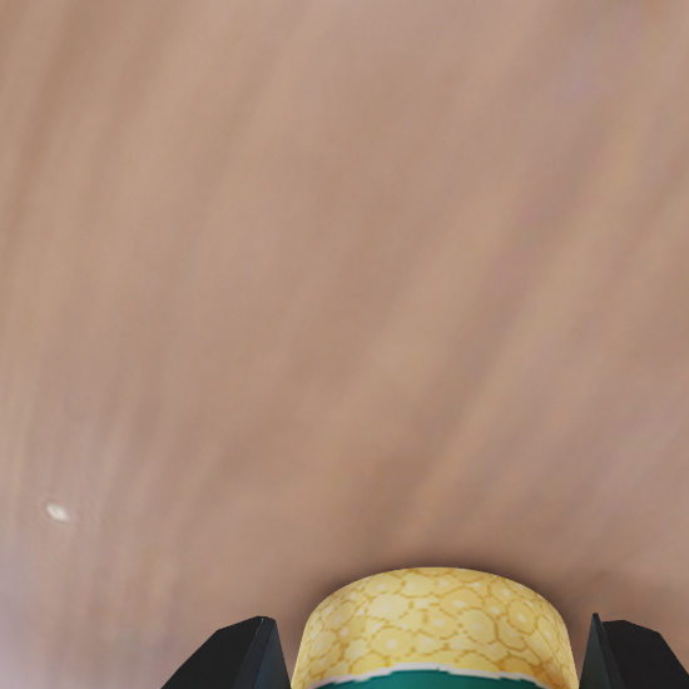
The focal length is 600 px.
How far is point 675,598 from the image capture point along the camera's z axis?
4.72 inches

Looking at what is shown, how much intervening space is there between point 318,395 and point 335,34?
6.3 cm

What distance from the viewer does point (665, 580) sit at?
11.8cm

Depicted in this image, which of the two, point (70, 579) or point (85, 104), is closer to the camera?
point (85, 104)

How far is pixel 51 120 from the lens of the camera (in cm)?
9.9

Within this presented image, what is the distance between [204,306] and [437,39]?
62 mm

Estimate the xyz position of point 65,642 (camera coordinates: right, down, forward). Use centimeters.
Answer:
(-8.9, 9.4, 15.9)

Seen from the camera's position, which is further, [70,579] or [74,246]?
[70,579]

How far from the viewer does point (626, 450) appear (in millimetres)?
106

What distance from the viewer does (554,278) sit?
0.315ft

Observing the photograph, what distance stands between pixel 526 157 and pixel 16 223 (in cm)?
9.9

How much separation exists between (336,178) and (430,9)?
0.032 m

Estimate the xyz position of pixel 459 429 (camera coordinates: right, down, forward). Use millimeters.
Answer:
(21, 16, 109)

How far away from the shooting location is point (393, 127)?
0.091 m

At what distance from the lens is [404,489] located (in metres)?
0.116

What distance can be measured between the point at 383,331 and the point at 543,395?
0.031 m

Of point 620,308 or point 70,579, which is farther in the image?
point 70,579

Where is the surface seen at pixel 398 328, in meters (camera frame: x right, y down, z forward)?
(0.009, -0.003, 0.103)

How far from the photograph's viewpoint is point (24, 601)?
155 millimetres

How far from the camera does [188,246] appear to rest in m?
0.104

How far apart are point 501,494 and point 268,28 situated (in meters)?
0.096
